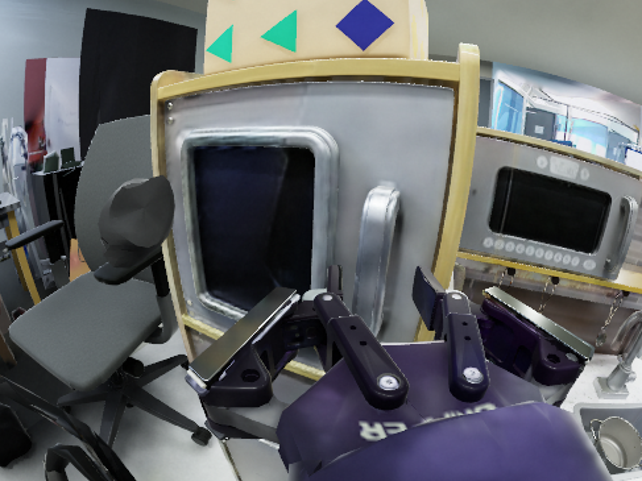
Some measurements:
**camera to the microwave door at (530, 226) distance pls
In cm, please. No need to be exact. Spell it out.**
thirty-four centimetres

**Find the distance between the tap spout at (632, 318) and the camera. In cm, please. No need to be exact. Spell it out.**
twenty-nine centimetres

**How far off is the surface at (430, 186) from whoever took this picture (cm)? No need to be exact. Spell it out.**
seventeen centimetres

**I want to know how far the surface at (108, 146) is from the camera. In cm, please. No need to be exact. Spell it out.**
seventy-seven centimetres

